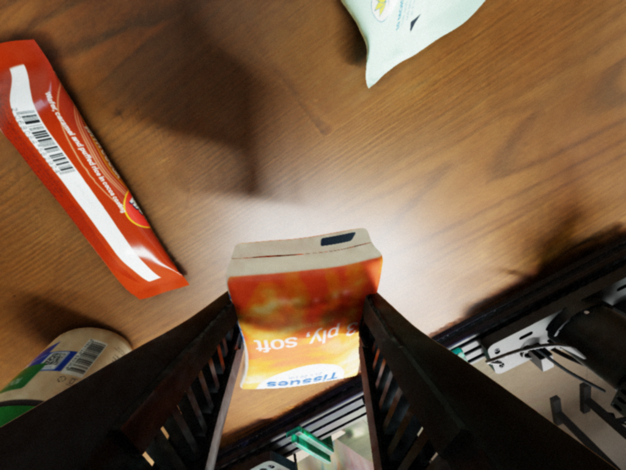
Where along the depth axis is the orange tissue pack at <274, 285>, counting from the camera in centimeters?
around 7.0 centimeters

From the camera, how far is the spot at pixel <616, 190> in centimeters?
around 23.3 centimeters

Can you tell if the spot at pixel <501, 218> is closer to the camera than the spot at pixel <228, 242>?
no

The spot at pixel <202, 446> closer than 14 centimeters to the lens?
yes

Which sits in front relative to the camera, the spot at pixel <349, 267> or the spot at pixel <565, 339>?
the spot at pixel <349, 267>

